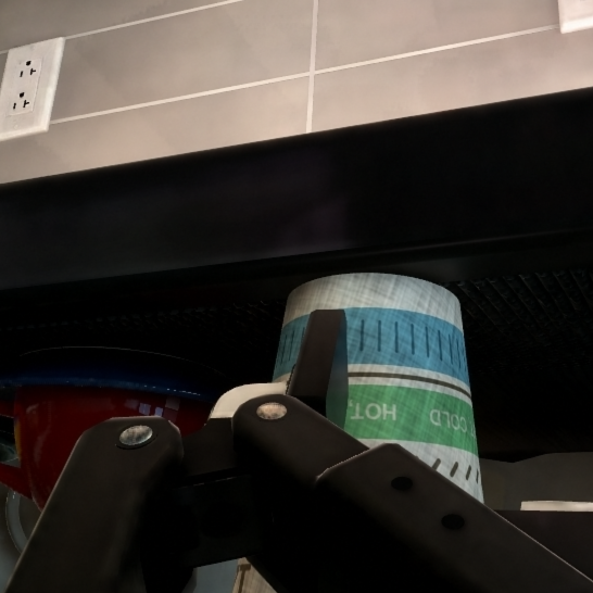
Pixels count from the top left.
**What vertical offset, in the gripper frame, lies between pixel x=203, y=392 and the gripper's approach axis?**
down 8.4 cm

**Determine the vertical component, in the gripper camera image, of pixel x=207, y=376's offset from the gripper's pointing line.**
down 8.5 cm

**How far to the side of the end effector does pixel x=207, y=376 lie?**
left 11.4 cm

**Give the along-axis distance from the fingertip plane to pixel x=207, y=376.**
~12.9 cm

